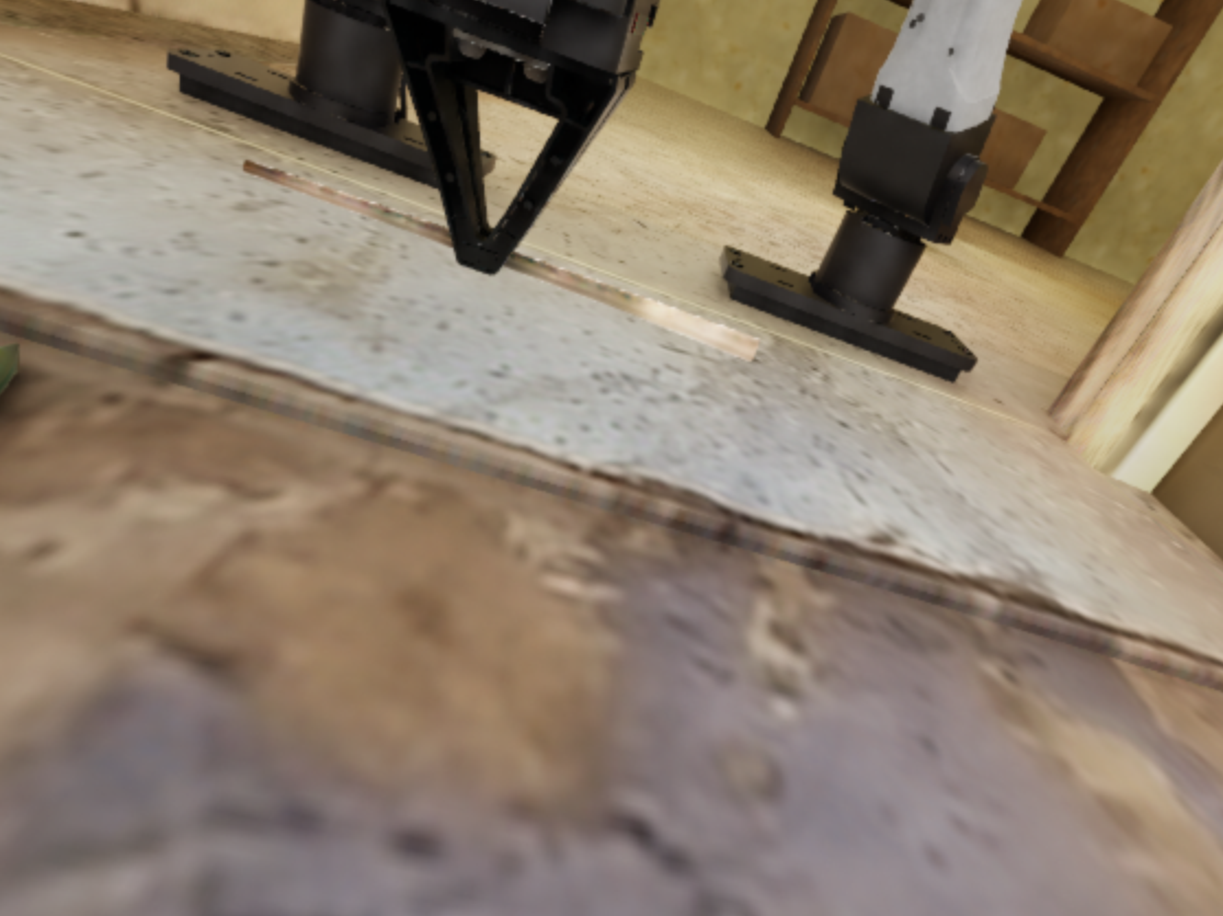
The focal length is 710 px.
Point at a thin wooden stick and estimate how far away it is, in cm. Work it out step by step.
Position in the image: (540, 270)
Opposite edges: (508, 258), (755, 351)
Apparent span = √((755 - 508)² + (351 - 258)²) = 264 px
Real span ≈ 9.2 cm
Depth = focal length × real span / apparent span = 710 × 9.2 / 264 = 24.7 cm
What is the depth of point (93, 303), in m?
0.228
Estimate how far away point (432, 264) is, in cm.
35.8
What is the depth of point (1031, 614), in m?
0.276
